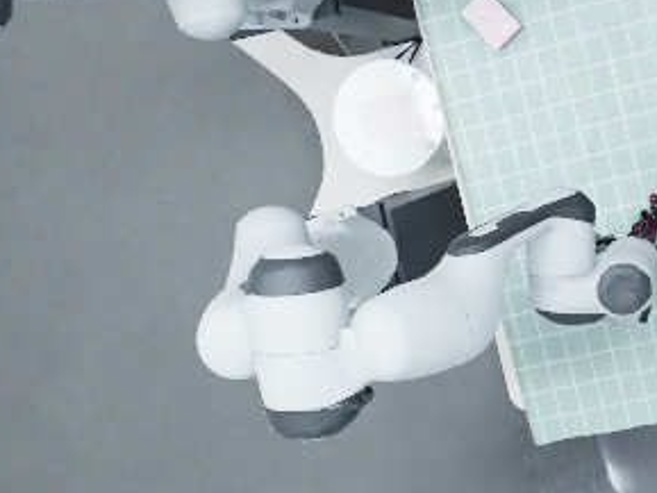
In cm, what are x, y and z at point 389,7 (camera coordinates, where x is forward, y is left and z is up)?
(194.1, -12.0, 47.2)

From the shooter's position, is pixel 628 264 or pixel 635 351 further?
pixel 635 351

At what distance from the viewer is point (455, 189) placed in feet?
7.062

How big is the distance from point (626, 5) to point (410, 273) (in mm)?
604

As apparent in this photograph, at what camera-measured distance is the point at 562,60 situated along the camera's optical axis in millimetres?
1575

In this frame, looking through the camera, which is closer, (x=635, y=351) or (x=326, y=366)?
(x=326, y=366)

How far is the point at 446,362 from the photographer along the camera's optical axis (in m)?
1.092

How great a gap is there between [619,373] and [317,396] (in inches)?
29.41

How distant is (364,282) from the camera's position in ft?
5.346

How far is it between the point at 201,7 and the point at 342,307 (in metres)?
0.506

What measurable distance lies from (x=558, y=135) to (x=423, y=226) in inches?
15.19

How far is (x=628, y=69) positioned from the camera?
5.038 ft

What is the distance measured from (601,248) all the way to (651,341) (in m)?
0.264

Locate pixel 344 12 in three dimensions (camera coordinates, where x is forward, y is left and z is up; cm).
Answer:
(178.7, -2.9, 42.3)

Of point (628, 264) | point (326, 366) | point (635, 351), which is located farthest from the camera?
point (635, 351)

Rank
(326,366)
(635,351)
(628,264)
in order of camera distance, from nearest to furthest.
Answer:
(326,366) → (628,264) → (635,351)

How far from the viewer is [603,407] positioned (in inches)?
64.61

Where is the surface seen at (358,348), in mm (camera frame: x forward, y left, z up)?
(1071, -32, -111)

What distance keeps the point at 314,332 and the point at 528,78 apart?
2.425ft

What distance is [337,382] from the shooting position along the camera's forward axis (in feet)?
3.534

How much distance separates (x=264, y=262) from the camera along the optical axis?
1.082m

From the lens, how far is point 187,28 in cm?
138.5
